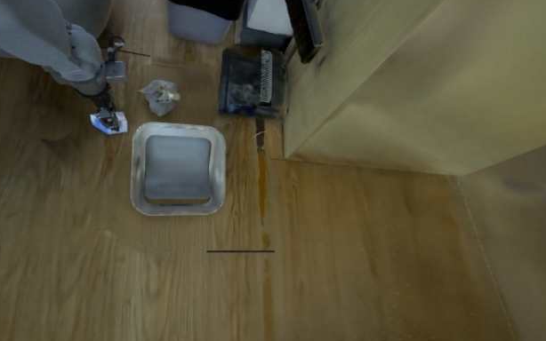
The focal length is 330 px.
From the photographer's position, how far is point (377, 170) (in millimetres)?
1219

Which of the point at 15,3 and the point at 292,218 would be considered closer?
the point at 15,3

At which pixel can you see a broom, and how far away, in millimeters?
[313, 41], 800 millimeters

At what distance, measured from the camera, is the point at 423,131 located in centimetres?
94.4

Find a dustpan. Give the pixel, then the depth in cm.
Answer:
(246,89), 113.9 cm

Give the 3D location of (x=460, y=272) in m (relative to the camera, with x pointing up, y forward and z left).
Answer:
(-0.369, 1.190, -0.678)

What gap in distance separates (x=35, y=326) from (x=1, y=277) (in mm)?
136

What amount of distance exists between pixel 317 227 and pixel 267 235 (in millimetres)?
173

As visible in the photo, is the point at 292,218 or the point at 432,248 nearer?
the point at 292,218

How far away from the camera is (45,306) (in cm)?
75.1

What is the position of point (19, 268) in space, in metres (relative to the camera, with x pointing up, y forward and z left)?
(-0.228, 0.758, 0.590)

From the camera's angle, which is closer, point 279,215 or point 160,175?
point 160,175

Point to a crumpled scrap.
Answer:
(164,102)

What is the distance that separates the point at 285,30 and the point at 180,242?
76.6 cm

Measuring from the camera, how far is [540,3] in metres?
0.514

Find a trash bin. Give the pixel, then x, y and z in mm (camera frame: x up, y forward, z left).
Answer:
[192,21], at (479, 1044, 259)

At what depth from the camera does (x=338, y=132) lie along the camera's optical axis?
3.045 ft

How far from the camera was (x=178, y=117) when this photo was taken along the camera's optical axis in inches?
40.16

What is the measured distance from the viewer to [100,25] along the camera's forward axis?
0.913 meters

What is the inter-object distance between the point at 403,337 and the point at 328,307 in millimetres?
271

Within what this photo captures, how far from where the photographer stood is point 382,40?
2.111 ft
